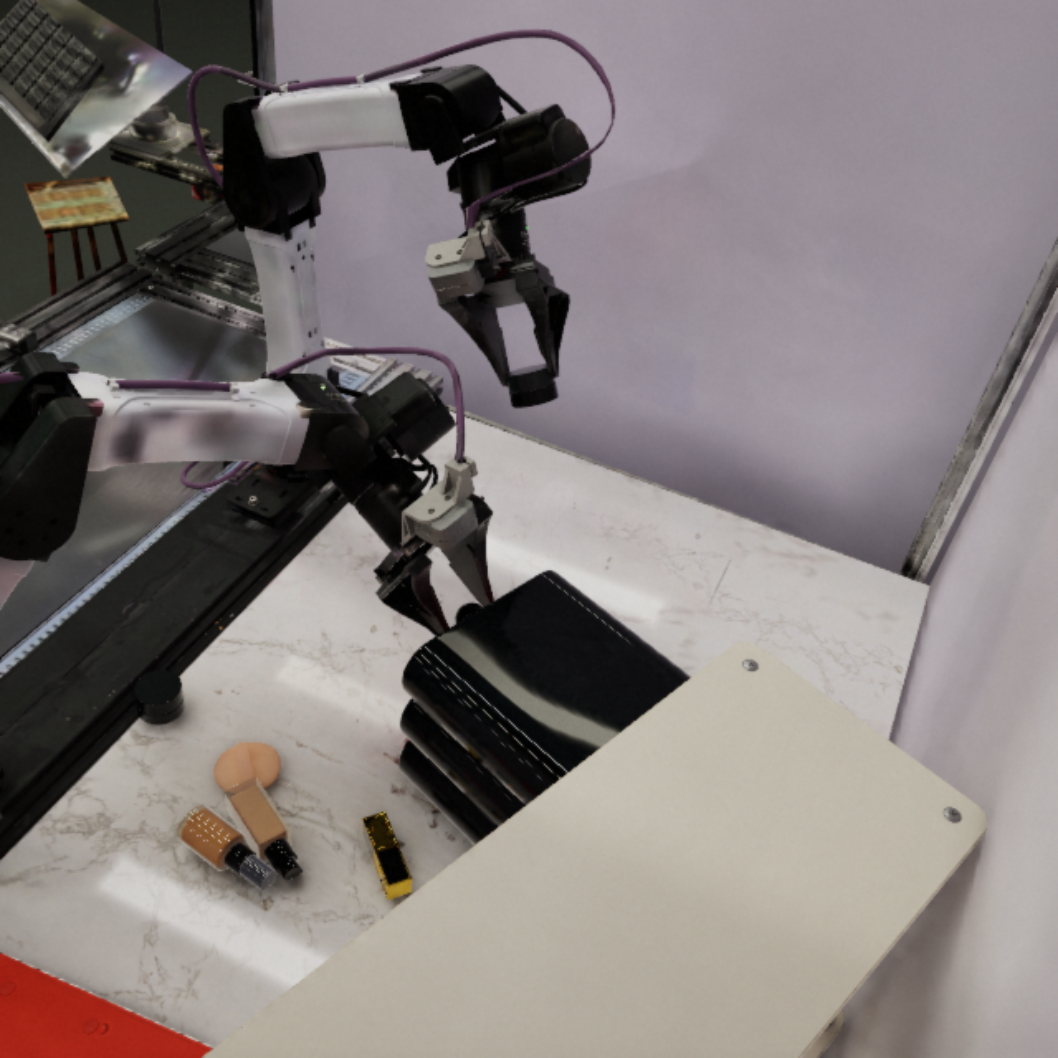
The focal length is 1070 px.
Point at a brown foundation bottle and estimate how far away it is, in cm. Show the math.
Position in the image: (209, 842)
Opposite edges: (183, 816), (243, 861)
Span in pixels = sqrt((243 - 183)^2 + (861 - 816)^2) = 75 px
Physical span: about 6.9 cm
Depth = focal length * physical span / span in pixels = 1070 * 6.9 / 75 = 98.4 cm
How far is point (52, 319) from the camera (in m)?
1.595
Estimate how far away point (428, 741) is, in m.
0.956
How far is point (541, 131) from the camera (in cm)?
90.7
